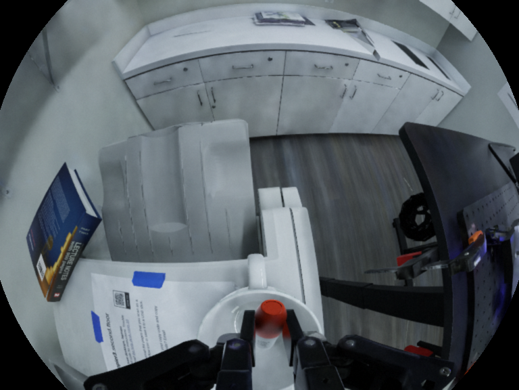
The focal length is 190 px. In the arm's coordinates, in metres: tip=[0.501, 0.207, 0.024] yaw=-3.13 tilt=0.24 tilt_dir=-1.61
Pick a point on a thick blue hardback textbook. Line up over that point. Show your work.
Thick blue hardback textbook: at (62, 243)
Spot straight below the gripper: (268, 318)
Gap right in the picture ≈ -0.364 m
Gap up in the picture ≈ 0.031 m
Picture right, in the arm's axes = (cos(yaw), sin(yaw)) = (cos(-3.13), sin(-3.13)) = (-1.000, -0.012)
Picture up, in the arm's axes = (-sin(yaw), cos(yaw)) = (0.012, -1.000)
Move = gap right · picture right + gap up · picture up = -0.364 · (-1.000, -0.012) + 0.031 · (0.012, -1.000) = (0.364, -0.027) m
New position = tip + move = (0.501, 0.207) + (0.364, -0.027) = (0.865, 0.180) m
Distance to move = √(0.364² + (-0.027)²) = 0.365 m
Lined up already (within 0.02 m)? 0.365 ≥ 0.02, so no
